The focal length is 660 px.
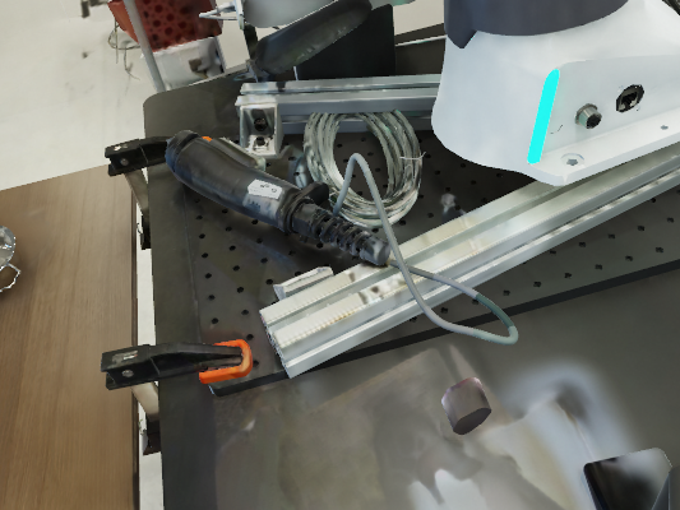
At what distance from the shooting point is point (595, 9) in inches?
17.35

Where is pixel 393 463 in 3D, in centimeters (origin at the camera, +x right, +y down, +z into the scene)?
(3.6, 13.9, 44.1)

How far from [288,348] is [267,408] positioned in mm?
56

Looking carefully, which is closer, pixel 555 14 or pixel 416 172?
pixel 555 14

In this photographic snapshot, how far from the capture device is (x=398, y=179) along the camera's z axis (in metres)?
0.584

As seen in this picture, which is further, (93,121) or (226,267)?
(93,121)

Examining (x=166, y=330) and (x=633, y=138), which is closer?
(x=633, y=138)

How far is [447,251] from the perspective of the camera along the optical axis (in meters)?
0.495

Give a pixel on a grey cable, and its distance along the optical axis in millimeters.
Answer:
(502, 339), 409 millimeters

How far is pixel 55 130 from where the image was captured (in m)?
2.198

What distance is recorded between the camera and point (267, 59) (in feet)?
1.962

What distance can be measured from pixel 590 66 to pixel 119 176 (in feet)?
1.835

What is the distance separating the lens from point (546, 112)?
0.470 m

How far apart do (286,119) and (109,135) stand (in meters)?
1.639

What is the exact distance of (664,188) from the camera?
0.559 metres

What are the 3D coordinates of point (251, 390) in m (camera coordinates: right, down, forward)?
(-0.066, 0.102, 0.491)

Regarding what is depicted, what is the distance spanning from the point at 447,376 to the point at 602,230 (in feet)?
0.602

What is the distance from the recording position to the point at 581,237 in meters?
0.539
